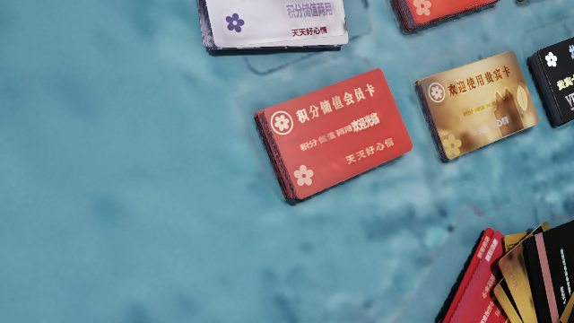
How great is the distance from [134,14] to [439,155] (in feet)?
0.683

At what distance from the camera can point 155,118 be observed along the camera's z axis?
1.096ft

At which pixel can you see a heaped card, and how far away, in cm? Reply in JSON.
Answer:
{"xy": [516, 264], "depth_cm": 39.4}

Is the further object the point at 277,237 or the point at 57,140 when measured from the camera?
the point at 277,237

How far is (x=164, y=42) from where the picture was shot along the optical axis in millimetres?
342

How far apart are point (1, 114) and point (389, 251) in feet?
0.752

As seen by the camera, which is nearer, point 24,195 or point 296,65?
point 24,195

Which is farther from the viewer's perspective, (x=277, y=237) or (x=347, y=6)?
(x=347, y=6)

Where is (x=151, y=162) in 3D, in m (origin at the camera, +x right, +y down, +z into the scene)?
(-0.072, 0.001, 0.330)

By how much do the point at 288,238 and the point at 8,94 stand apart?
165 millimetres

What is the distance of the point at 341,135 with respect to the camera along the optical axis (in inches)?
14.32

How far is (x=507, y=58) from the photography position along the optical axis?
0.429m

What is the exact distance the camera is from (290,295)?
34.9 centimetres

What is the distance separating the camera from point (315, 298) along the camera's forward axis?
35.4cm

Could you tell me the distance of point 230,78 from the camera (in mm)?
354

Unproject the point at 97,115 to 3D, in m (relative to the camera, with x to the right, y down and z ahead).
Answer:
(-0.099, -0.024, 0.322)

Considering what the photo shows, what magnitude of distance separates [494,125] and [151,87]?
228 millimetres

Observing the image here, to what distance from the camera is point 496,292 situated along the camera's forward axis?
1.266ft
